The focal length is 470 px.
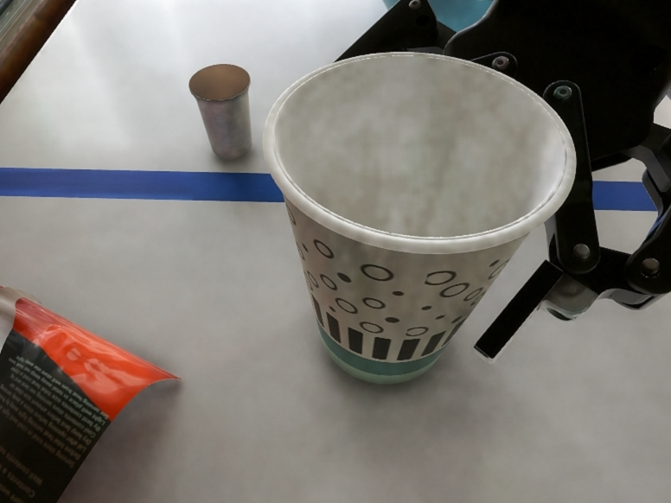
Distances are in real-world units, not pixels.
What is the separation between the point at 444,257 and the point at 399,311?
3.2cm

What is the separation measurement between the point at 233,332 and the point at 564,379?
15.1 centimetres

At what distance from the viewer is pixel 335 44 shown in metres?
0.38

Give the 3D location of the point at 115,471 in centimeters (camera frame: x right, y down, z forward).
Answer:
(-8.6, 8.6, 18.6)

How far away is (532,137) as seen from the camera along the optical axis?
14.4 centimetres

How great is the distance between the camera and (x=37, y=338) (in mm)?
168

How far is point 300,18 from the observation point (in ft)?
1.31

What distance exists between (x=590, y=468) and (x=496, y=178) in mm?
122

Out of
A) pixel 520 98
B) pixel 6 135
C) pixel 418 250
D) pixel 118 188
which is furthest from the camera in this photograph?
pixel 6 135

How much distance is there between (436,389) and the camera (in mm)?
207

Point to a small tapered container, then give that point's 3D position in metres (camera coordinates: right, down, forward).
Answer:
(222, 91), at (-0.062, -0.088, 0.258)

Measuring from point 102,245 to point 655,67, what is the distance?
258 millimetres

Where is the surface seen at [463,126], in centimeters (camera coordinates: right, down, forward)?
(4.5, -4.4, 16.6)

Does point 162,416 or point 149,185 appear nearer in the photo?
point 162,416

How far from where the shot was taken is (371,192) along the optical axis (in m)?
0.20

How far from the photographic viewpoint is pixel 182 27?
39.0 cm

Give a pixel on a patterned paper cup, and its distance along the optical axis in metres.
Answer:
[411,172], 0.189 metres

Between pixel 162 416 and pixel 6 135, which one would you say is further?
pixel 6 135

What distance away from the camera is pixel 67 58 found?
14.21 inches
